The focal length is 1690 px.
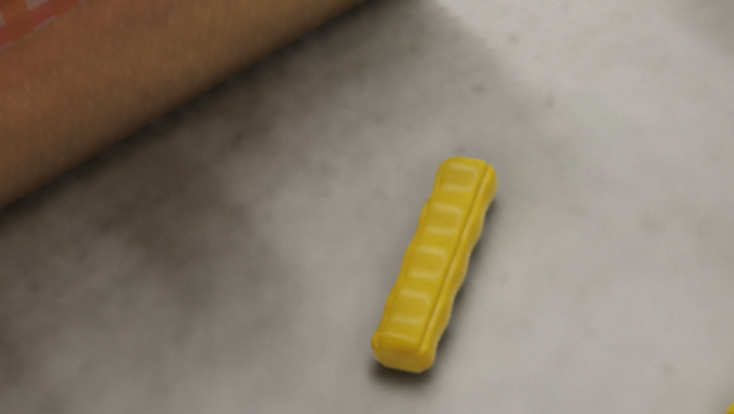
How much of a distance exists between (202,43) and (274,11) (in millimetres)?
20

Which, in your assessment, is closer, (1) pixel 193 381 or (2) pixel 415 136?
(1) pixel 193 381

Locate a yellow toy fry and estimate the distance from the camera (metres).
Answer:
[400, 326], 0.345 metres

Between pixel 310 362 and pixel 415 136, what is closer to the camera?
pixel 310 362

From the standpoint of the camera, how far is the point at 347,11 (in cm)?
42.0

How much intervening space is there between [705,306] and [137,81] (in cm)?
13.8

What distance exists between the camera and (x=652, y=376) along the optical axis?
1.117ft

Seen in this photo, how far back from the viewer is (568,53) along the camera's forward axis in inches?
15.69

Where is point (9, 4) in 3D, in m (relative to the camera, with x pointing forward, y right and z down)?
(0.338, -0.072, -0.040)

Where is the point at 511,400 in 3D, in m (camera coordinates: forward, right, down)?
(0.343, 0.029, 0.039)

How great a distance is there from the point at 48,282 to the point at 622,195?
130 mm

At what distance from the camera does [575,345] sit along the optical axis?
34.8 cm

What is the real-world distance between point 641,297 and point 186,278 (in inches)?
3.94

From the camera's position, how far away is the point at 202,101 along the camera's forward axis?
1.342 feet

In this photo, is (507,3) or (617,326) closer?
(617,326)

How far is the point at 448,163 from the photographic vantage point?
37.0cm

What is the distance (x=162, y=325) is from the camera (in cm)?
36.9

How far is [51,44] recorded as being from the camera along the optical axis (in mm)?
357
